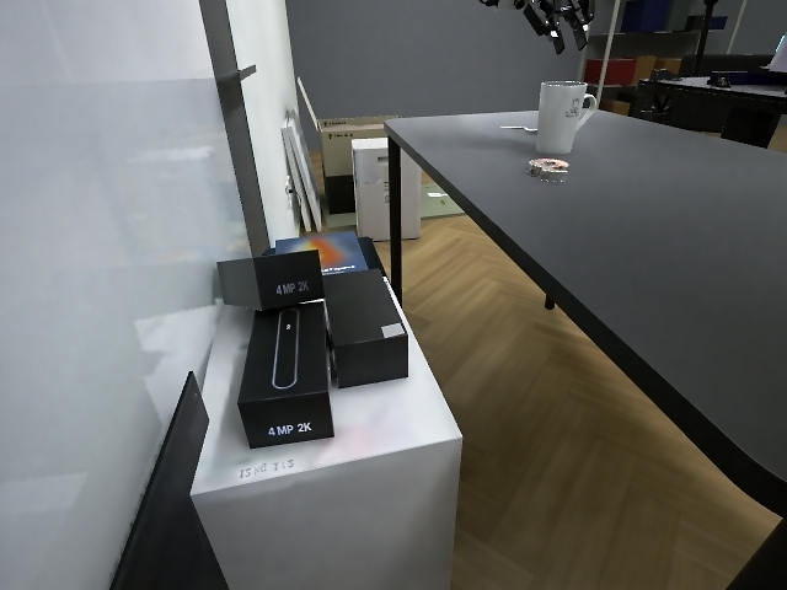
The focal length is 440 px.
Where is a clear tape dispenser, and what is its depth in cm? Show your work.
Pixel: (549, 170)
Edge pixels: (527, 167), (568, 171)
Apparent span = √((568 − 527)² + (171 − 167)²) = 41 px
True span ≈ 7.3 cm
Depth = focal length × true span ÷ apparent span = 440 × 7.3 ÷ 41 = 78.3 cm
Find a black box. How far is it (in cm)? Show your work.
Pixel: (357, 354)
Edge pixels: (328, 332), (401, 320)
Apparent span = √((401 − 328)² + (332 − 320)²) = 74 px
True span ≈ 10.4 cm
Depth = focal length × true span ÷ apparent span = 440 × 10.4 ÷ 74 = 61.8 cm
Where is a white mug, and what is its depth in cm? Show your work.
Pixel: (565, 94)
Edge pixels: (563, 153), (569, 81)
Apparent span = √((569 − 563)² + (153 − 81)²) = 72 px
True span ≈ 14.5 cm
Depth = focal length × true span ÷ apparent span = 440 × 14.5 ÷ 72 = 88.6 cm
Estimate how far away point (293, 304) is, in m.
0.639
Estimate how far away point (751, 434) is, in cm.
26.8
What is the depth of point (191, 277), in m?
0.637
